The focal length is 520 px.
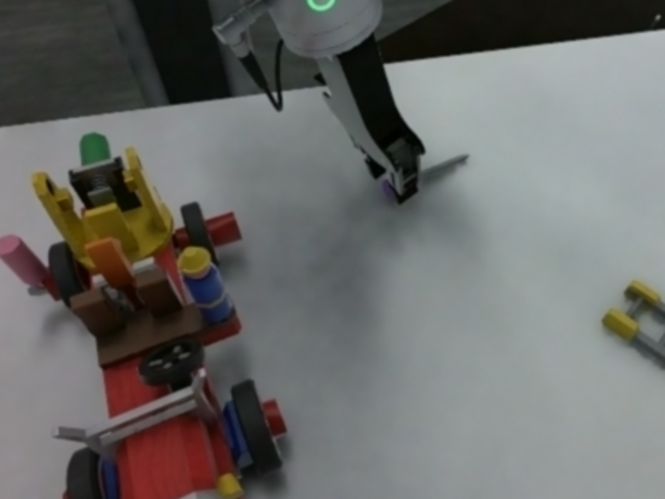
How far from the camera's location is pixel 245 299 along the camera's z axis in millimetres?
356

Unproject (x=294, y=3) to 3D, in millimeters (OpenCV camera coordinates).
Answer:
(-17, -113, 236)

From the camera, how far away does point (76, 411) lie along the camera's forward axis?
1.040 feet

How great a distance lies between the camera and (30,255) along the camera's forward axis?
1.039 feet

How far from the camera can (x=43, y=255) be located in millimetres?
390

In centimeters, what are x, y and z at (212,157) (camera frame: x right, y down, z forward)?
(-9.9, -7.8, 44.5)

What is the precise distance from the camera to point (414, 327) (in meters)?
0.334

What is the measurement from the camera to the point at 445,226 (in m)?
0.383

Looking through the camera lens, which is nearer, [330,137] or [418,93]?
[330,137]

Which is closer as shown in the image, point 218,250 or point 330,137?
point 218,250

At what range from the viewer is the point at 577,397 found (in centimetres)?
29.8

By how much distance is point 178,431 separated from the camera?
0.235m

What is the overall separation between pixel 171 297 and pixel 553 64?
17.04 inches

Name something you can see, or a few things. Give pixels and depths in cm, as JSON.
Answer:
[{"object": "firefighter", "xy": [211, 300], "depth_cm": 27.2}, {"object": "orange toy block", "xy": [120, 266], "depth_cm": 27.1}, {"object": "toy ladder", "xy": [660, 351], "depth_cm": 30.1}, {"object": "toy truck wheel", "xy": [250, 420], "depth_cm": 25.6}, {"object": "chassis", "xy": [188, 488], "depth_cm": 22.0}, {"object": "seat", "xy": [110, 329], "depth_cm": 28.4}]

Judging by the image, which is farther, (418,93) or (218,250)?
(418,93)

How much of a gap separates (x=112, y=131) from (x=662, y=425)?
1.541 feet

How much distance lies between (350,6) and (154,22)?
21.35 inches

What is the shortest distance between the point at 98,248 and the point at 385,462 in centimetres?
18.4
